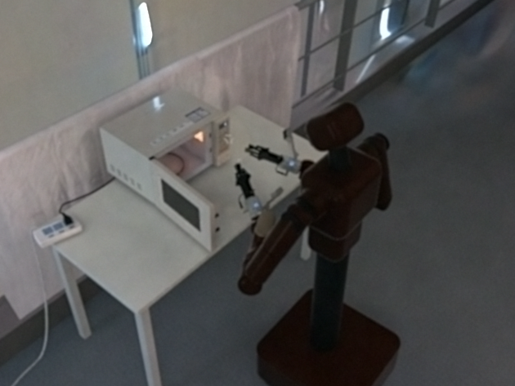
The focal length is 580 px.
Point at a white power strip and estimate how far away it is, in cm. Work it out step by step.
Pixel: (52, 232)
Edges: (36, 240), (79, 221)
Apparent span = sqrt((79 - 36)^2 + (240 - 221)^2) = 47 px
Physical span: about 17.4 cm
Distance = focal length * physical span / apparent span = 580 * 17.4 / 47 = 214.7 cm
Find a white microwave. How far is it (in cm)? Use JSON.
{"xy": [172, 124], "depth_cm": 242.2}
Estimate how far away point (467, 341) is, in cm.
293.8
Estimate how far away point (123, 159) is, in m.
2.394
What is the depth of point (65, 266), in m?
2.431
